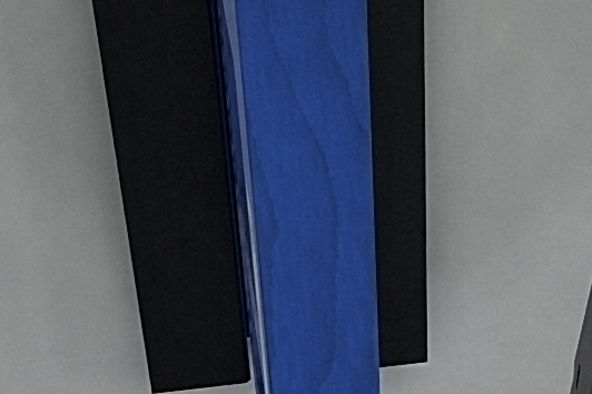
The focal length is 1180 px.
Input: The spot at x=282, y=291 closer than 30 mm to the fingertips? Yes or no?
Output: no
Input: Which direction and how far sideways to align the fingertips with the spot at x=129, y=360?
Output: left 35 mm
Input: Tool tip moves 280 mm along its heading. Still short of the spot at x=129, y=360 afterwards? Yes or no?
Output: no
